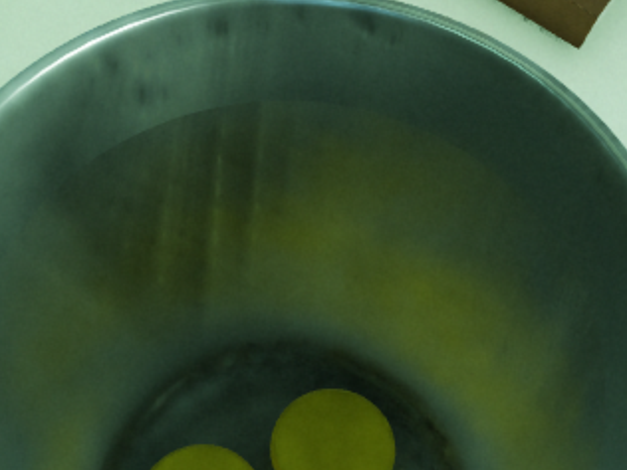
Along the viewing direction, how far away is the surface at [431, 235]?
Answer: The depth is 5.6 inches.
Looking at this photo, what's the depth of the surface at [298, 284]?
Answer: Depth: 6.4 inches.
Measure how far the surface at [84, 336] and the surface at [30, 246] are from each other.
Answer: Best guess: 0.9 inches.
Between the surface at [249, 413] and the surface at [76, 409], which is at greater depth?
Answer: My answer is the surface at [249, 413].
